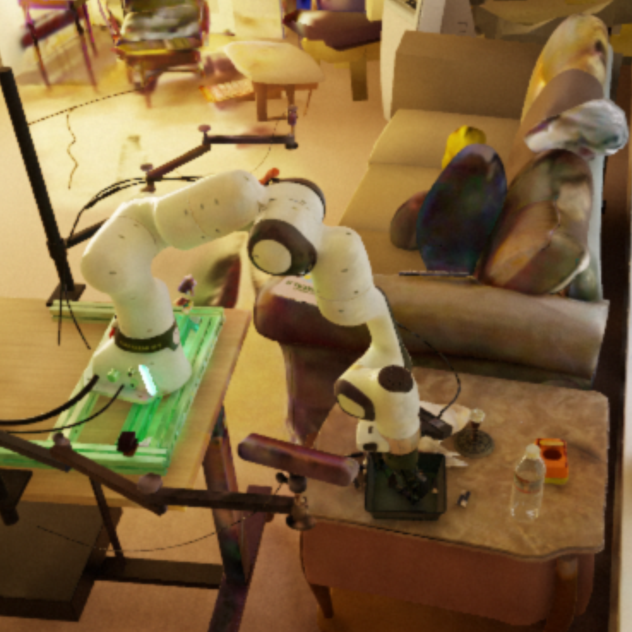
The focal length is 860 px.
### Am I right that the clear plastic bottle near column 528, row 495 is closer to the camera than the dark pillow near column 458, row 223, or not?
Options: Yes | No
Yes

### I want to know how far the dark pillow near column 458, row 223 is from the clear plastic bottle near column 528, row 495.
Options: 0.42m | 0.86m
0.86m

### Is point column 216, row 192 nearer to the camera than point column 177, row 591, or the other way round?
Options: point column 177, row 591 | point column 216, row 192
point column 216, row 192

